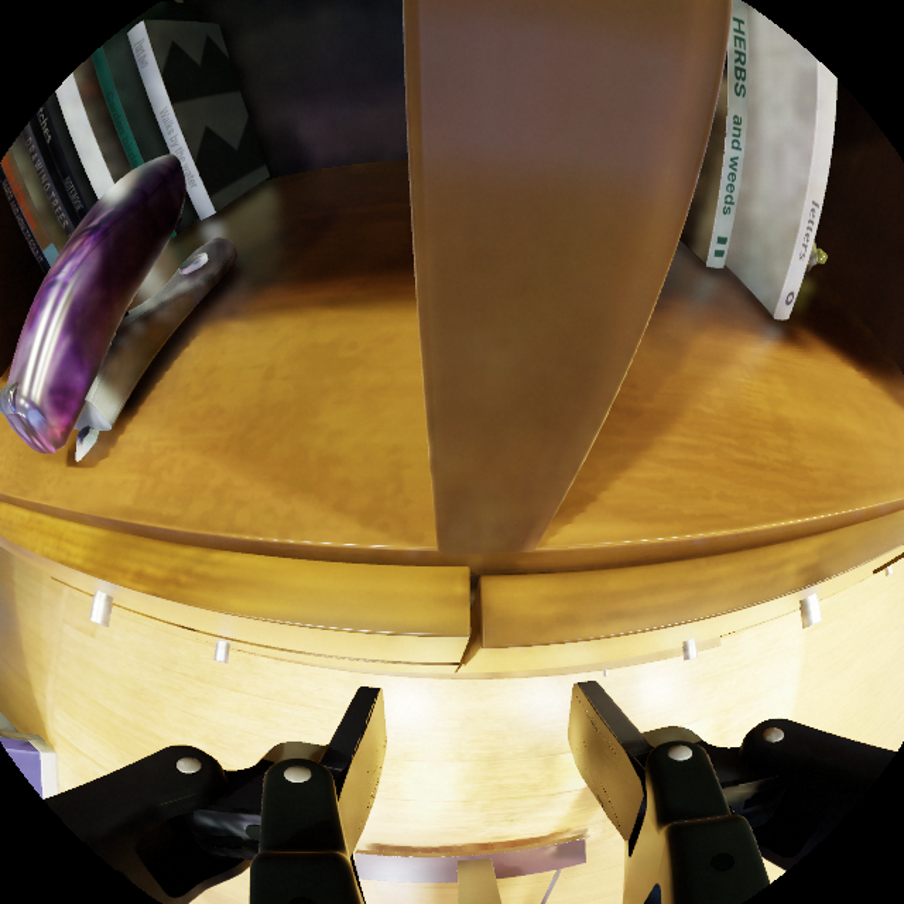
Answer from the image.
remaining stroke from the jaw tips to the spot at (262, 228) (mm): 58
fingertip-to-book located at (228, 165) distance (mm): 387
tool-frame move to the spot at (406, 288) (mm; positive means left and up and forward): (+23, +131, +15)
